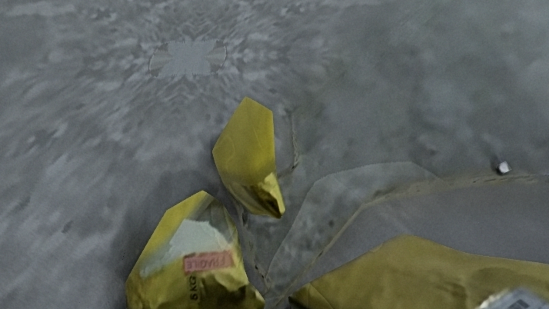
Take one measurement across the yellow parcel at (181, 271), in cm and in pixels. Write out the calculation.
Real size ≈ 18.7 cm
Opposite edges: (125, 293), (241, 248)
Size in pixels = √((241 − 125)² + (293 − 248)²) = 124 px
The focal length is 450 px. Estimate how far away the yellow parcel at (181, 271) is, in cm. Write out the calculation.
Depth = focal length × real size / size in pixels = 450 × 18.7 / 124 = 67.9 cm
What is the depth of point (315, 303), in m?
0.663
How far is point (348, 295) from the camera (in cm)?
63.3
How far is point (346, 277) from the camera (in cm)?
65.6
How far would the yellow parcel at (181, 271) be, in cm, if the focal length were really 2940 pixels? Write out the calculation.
Depth = focal length × real size / size in pixels = 2940 × 18.7 / 124 = 443.4 cm
